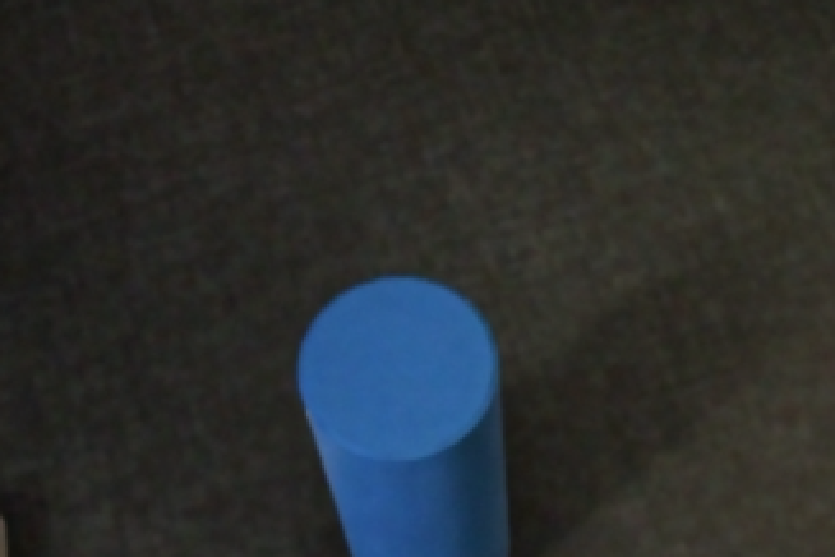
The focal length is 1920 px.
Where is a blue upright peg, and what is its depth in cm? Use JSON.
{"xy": [422, 466], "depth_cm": 15.2}
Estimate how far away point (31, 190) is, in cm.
21.4
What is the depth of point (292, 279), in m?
0.21
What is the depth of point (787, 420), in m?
0.20
